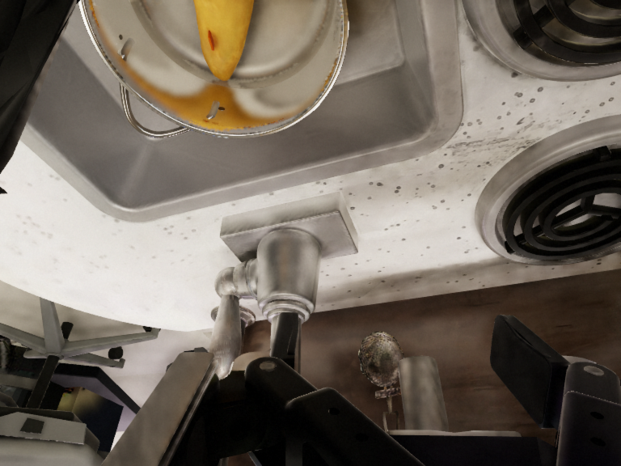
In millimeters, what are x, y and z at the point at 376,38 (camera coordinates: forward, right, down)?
(263, 42, -125)

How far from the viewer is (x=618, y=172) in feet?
0.79

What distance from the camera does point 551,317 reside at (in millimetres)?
339

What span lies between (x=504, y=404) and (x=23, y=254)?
0.41 metres

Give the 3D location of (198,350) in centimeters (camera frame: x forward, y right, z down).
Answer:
(190.4, -51.8, 54.4)

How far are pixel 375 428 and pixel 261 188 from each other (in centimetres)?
21.1

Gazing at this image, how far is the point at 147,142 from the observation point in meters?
0.33

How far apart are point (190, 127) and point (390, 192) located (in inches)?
5.33

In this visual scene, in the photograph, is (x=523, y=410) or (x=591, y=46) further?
(x=523, y=410)

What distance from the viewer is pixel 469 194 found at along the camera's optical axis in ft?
0.92

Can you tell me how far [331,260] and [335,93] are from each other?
134mm

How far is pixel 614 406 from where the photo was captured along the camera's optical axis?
0.09 m

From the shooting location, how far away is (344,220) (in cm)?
27.9

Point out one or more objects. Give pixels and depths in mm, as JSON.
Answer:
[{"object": "yellow toy carrot", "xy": [229, 33], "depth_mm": 234}, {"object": "hanging utensil", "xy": [377, 358], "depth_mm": 317}, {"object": "desk chair", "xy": [23, 426], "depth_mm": 1246}]

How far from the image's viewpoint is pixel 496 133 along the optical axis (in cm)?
23.9

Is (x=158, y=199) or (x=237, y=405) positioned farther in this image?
(x=158, y=199)

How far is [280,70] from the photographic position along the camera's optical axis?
0.905 ft

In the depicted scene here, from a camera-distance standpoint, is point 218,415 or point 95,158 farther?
point 95,158
